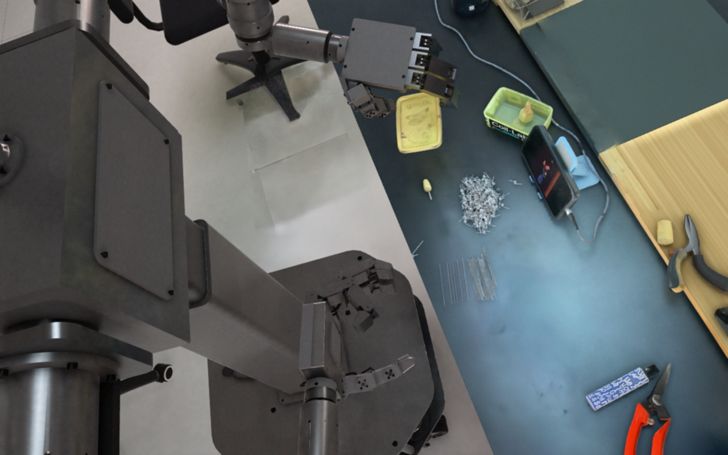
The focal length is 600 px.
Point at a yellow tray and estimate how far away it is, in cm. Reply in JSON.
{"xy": [410, 116], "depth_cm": 103.2}
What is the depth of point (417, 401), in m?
1.334
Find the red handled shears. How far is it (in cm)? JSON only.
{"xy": [654, 397], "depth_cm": 82.9}
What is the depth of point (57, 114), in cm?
61.3
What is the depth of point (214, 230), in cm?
91.5
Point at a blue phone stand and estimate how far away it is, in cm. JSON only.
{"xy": [576, 171], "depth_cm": 98.1}
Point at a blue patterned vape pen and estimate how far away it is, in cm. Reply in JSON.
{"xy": [620, 384], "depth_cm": 84.9}
